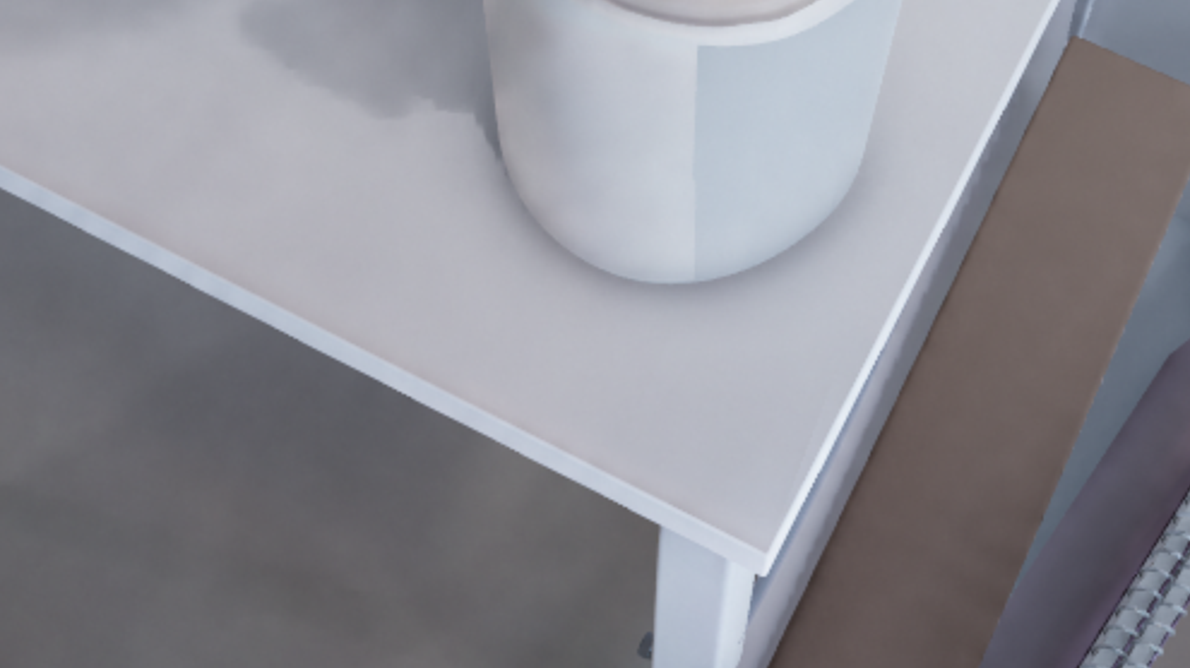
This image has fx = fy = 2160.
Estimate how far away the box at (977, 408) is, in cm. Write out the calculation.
Physical size ≈ 6.0 cm
Endpoints: (906, 375), (1072, 453)
Size in pixels = √((1072 - 906)² + (453 - 375)²) = 183 px
Distance from the camera = focal length · physical size / size in pixels = 2160 · 6.0 / 183 = 70.8 cm
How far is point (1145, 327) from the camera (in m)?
0.965
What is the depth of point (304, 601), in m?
1.249
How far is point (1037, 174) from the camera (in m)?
0.778
